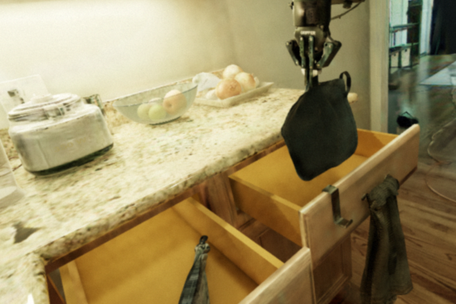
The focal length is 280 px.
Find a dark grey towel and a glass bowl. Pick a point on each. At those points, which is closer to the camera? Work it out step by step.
Dark grey towel: at (379, 266), depth ~ 62.1 cm
Glass bowl: at (156, 115), depth ~ 87.7 cm
Depths: 62.1 < 87.7
Closer: dark grey towel
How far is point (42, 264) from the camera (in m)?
0.407
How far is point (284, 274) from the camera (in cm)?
36.9
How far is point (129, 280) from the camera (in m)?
0.555
